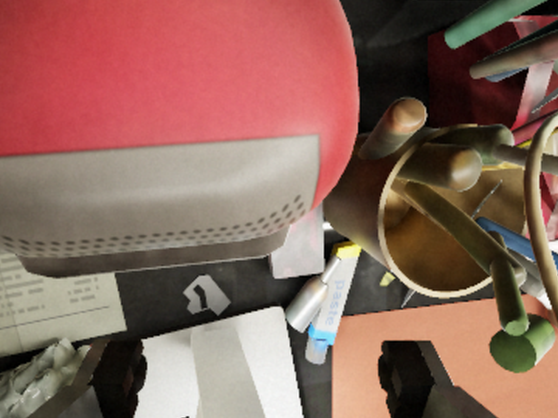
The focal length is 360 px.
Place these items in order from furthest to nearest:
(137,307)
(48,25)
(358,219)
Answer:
(137,307) → (358,219) → (48,25)

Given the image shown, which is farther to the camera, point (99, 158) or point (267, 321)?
point (267, 321)

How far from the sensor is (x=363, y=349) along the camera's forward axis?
1.029ft

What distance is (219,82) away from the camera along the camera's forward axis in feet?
0.270

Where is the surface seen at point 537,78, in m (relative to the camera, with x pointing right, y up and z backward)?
(0.141, 0.072, -0.203)

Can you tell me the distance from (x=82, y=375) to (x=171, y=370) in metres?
0.185

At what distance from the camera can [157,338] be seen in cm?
26.5

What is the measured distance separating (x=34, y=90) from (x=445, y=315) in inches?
13.31

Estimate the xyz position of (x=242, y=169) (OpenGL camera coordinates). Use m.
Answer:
(-0.009, 0.010, -0.088)

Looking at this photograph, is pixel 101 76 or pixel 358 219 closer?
pixel 101 76

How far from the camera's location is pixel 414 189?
0.705 feet

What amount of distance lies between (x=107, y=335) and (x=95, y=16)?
0.248 meters

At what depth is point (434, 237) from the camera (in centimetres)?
25.5

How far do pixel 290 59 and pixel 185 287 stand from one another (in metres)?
0.220

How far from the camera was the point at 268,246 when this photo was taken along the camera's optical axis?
11.7cm

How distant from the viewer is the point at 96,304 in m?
0.258

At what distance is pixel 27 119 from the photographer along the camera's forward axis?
0.246 ft
